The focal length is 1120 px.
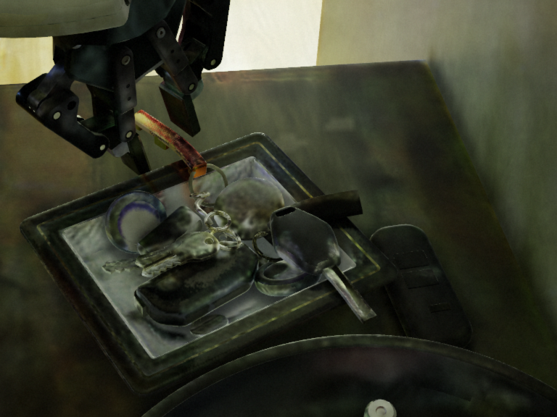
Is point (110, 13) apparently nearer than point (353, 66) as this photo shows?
Yes

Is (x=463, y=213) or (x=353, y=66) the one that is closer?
(x=463, y=213)

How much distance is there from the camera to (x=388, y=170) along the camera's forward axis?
0.716 metres

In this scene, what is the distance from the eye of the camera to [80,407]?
56.9cm

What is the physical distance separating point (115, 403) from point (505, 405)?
7.67 inches

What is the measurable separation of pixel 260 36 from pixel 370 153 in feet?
4.716

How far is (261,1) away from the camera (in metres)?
2.221

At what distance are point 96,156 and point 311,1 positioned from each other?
1654 mm

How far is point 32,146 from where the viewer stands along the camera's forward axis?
28.07 inches

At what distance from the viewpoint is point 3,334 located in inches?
23.64

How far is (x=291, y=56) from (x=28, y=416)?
5.193 feet

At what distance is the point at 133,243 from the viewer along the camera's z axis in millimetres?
636

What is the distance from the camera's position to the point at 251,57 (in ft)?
6.827

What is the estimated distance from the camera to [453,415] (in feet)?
1.789

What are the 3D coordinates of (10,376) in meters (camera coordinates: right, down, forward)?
(-0.139, 0.087, 0.580)

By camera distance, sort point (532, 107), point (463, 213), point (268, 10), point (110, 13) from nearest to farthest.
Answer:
point (110, 13) → point (532, 107) → point (463, 213) → point (268, 10)

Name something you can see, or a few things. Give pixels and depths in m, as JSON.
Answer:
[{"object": "oblong remote fob", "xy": [176, 295], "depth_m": 0.600}, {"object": "car key", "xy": [302, 238], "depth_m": 0.614}]

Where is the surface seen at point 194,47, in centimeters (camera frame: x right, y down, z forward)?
(-4.9, -9.5, 65.9)
